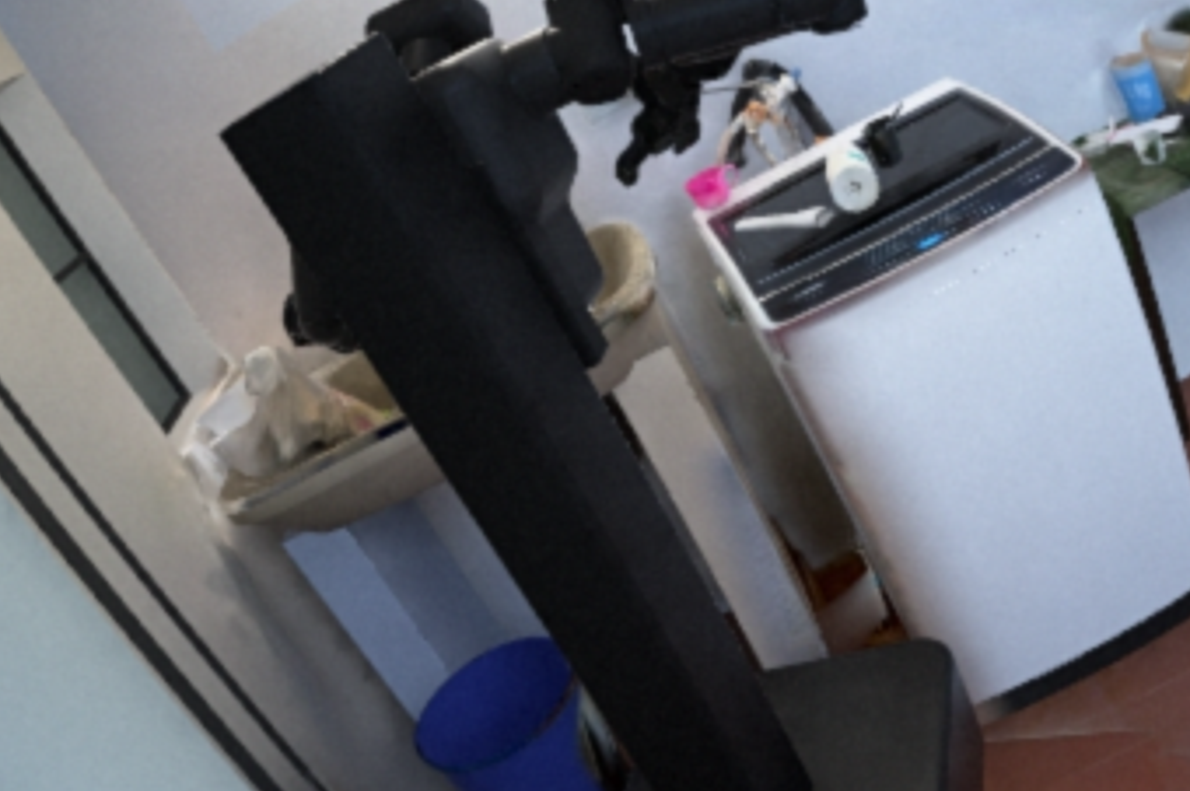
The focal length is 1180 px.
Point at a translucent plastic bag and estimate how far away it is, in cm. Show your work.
Pixel: (271, 439)
Opposite edges: (246, 475), (321, 382)
Apparent span = sqrt((321 - 246)^2 + (475 - 382)^2) = 119 px
True span: about 21.7 cm
Distance = focal length * true span / apparent span = 1180 * 21.7 / 119 = 215.2 cm
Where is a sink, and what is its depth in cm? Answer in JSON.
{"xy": [344, 474], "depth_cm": 204.9}
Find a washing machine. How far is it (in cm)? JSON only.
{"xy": [936, 166], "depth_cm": 173.3}
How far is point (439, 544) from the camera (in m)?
2.720
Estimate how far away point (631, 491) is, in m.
1.457
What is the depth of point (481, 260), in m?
1.282
